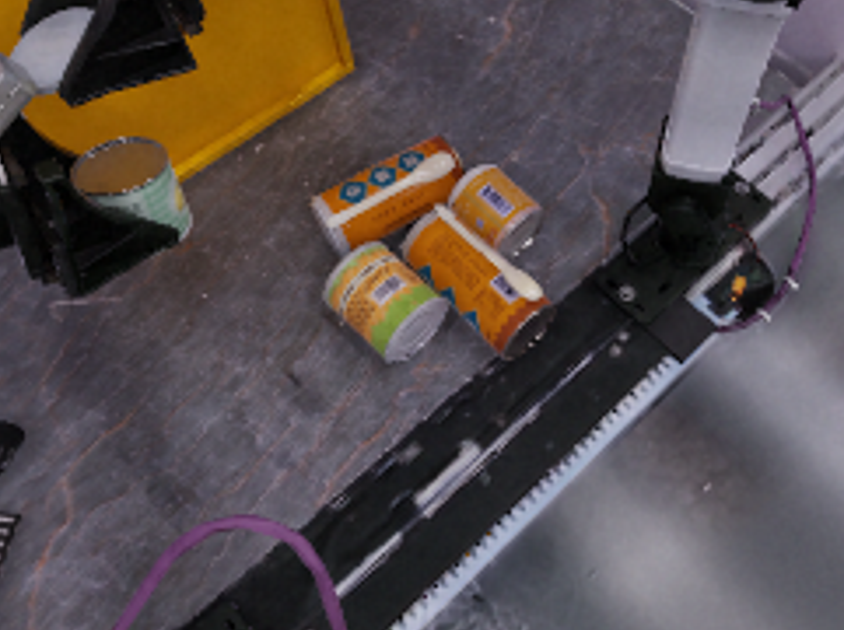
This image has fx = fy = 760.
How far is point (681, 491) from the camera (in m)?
0.653
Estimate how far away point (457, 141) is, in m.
0.840
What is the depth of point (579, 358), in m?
0.713
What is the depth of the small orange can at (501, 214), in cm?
77.8
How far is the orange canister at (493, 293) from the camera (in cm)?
70.7
